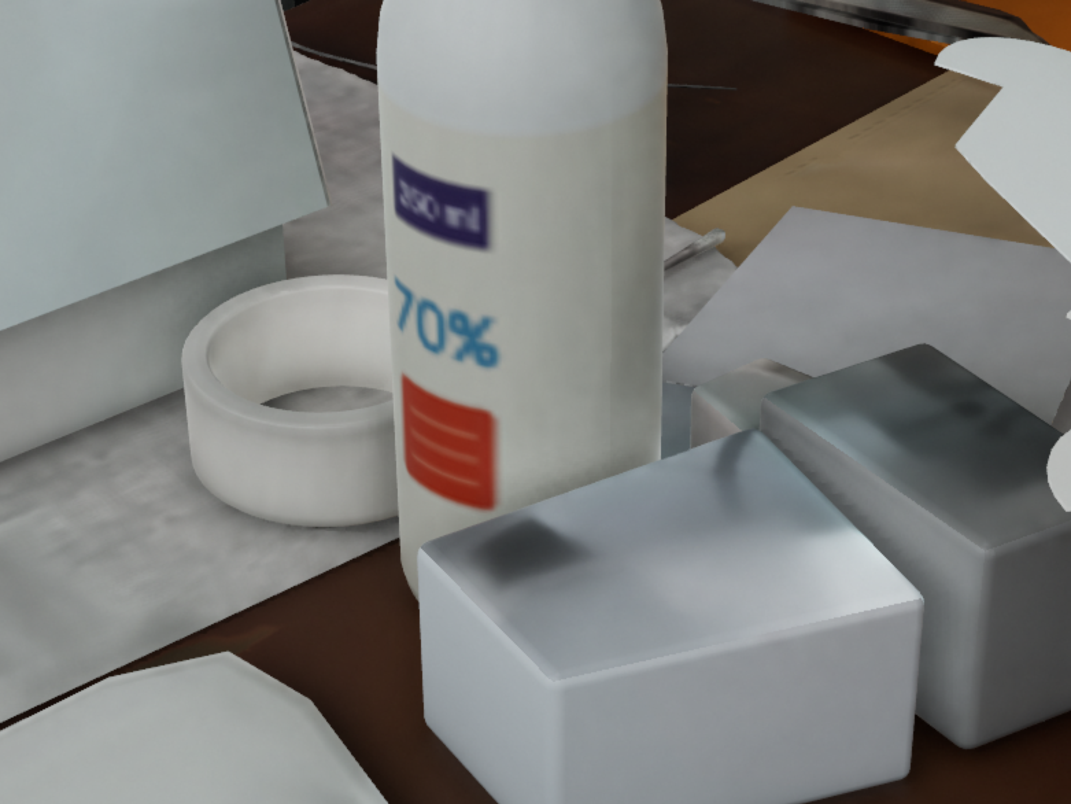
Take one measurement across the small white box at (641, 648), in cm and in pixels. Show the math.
Actual span: about 9.7 cm
Endpoints: (423, 702), (911, 583)
Apparent span = sqrt((911 - 423)^2 + (702 - 583)^2) = 502 px
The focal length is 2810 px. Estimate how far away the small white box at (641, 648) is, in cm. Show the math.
Distance = focal length * actual span / apparent span = 2810 * 9.7 / 502 = 54.3 cm
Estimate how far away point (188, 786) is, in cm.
50.7
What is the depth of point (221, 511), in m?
0.60
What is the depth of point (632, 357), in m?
0.54
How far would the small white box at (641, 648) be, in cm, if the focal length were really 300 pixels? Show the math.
Distance = focal length * actual span / apparent span = 300 * 9.7 / 502 = 5.8 cm
